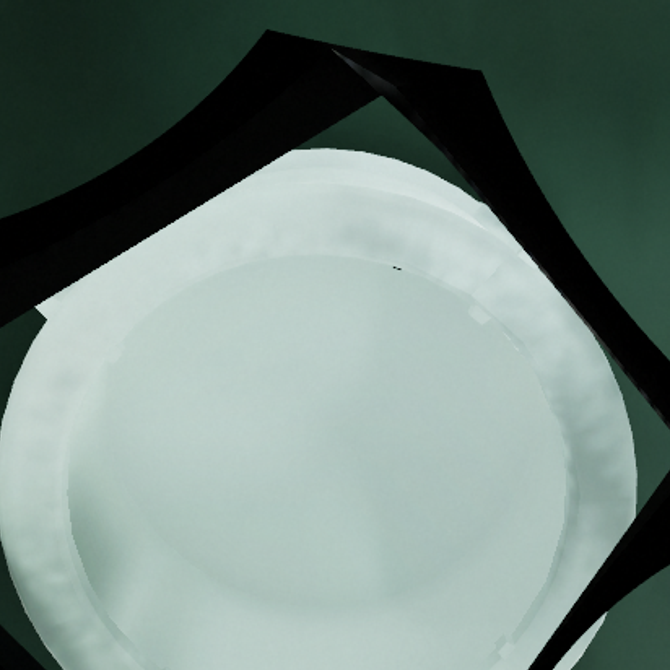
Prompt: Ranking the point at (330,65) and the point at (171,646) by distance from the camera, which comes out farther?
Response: point at (171,646)

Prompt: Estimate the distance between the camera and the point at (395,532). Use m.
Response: 0.127

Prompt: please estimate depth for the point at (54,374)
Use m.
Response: 0.088

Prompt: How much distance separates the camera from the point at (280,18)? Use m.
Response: 0.121

